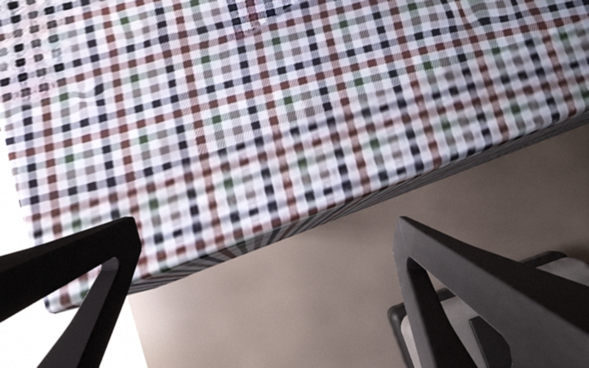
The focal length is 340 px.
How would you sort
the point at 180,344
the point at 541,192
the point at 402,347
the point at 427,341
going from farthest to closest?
the point at 541,192 > the point at 180,344 > the point at 402,347 > the point at 427,341

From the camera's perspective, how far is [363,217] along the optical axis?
0.987 metres

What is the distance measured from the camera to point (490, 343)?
2.422ft

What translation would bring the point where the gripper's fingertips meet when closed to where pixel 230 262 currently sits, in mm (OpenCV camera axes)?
(-173, 207, 848)

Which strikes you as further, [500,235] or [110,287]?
[500,235]

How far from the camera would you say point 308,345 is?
3.055 ft

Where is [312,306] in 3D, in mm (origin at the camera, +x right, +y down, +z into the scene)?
(49, 342, 947)

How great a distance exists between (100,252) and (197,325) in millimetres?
947

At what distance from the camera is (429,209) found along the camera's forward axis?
3.249 feet

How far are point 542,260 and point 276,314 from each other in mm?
705

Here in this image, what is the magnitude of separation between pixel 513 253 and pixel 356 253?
44.8cm

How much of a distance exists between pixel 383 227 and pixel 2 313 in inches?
38.33

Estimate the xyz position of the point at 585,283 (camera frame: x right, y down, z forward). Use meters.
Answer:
(0.654, 0.224, 0.765)

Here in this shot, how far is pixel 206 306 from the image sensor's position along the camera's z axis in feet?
3.109

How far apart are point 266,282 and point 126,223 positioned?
2.915 feet

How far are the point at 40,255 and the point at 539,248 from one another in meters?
1.186

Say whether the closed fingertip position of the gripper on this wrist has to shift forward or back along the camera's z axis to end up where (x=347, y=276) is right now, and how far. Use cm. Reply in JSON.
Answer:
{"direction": "forward", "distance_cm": 84.2}

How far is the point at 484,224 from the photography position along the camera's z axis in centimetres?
98.3

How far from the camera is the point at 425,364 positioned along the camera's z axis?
0.308ft

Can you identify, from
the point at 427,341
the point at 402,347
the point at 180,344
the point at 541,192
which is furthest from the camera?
the point at 541,192

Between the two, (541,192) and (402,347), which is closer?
(402,347)

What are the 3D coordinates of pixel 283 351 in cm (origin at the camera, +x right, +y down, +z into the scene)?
(-2.9, 45.8, 92.9)

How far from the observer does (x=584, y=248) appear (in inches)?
38.29

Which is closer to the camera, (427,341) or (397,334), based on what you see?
(427,341)

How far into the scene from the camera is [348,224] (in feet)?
3.226

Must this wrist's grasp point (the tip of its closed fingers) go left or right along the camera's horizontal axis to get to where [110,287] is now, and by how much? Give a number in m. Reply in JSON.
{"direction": "left", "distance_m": 0.045}

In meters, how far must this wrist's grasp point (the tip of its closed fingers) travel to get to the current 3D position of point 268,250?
0.873
